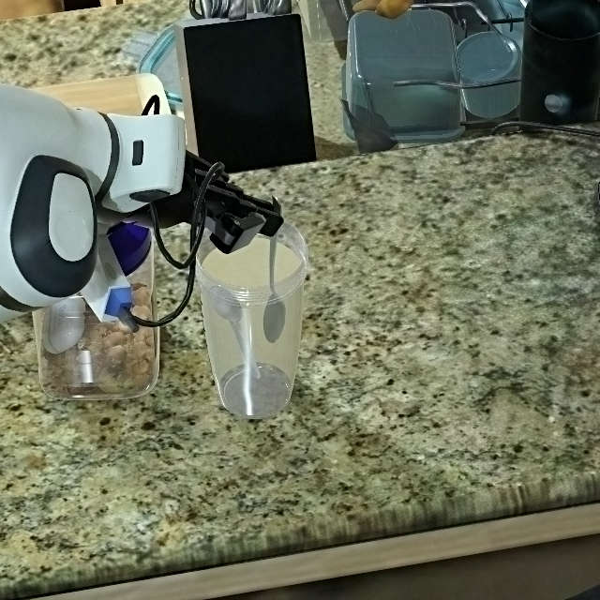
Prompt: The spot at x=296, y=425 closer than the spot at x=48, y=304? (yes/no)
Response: No

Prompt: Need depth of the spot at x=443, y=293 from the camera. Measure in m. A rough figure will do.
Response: 2.2 m

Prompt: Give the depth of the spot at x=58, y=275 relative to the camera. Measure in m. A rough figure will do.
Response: 1.7 m

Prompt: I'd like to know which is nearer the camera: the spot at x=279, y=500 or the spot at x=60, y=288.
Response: The spot at x=60, y=288

